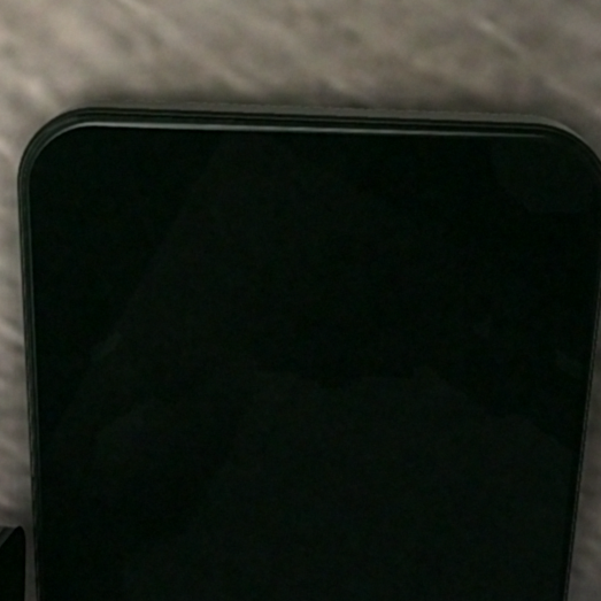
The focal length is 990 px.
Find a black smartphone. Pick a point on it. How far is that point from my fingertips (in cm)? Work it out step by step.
Where the fingertips would meet: pixel (328, 587), depth: about 14.4 cm
Black smartphone: pixel (374, 403), depth: about 13.1 cm
Ahead = object depth - fingertip depth = 13.1 - 14.4 = -1.3 cm
Right of the fingertips: about 0.6 cm
Down from the fingertips: about -3.0 cm
Straight-line distance = sqrt(ahead^2 + right^2 + down^2) = sqrt((-1.3)^2 + 0.6^2 + (-3.0)^2) = 3.3 cm
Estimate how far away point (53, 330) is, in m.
0.130
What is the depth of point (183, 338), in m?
0.130
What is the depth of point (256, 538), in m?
0.137
